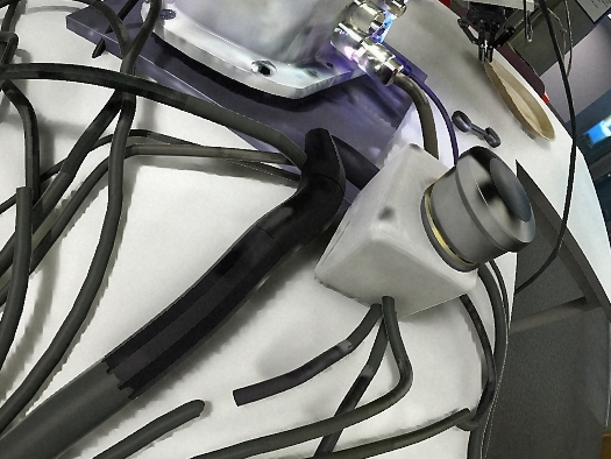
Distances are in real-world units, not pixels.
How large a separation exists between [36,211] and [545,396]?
2243 mm

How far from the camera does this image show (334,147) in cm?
16.9

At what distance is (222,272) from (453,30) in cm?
88.0

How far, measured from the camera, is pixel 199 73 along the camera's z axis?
0.181 metres

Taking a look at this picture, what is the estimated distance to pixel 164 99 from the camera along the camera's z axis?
0.416ft

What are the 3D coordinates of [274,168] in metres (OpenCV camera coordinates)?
(-0.017, -0.033, 0.174)

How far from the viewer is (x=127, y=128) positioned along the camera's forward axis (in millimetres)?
134

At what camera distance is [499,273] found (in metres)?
0.237

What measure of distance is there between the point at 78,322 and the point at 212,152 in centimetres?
10.0

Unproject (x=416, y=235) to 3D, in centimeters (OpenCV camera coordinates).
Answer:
(4.4, 0.2, 12.4)

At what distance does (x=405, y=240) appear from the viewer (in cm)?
12.1

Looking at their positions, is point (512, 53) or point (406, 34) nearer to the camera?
point (406, 34)

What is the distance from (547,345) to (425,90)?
83.69 inches

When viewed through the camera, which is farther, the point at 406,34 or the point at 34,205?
the point at 406,34

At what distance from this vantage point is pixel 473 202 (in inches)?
4.12

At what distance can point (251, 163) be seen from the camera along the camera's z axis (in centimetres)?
17.0

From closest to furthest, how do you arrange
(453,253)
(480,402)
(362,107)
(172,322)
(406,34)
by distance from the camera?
(172,322)
(453,253)
(480,402)
(362,107)
(406,34)
